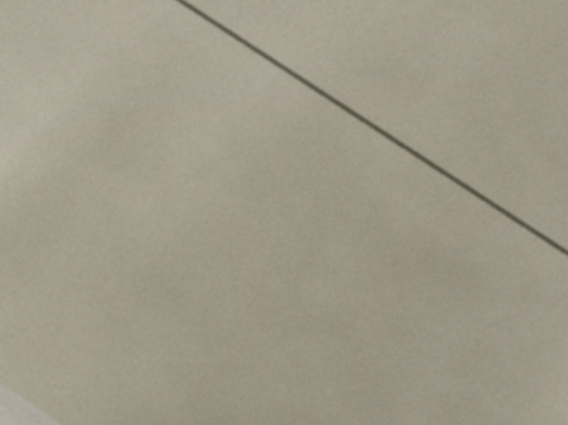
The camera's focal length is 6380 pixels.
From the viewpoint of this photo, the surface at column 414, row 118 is 0.852 m away.
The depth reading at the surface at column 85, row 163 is 0.844 m.
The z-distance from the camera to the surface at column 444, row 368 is 0.834 m.
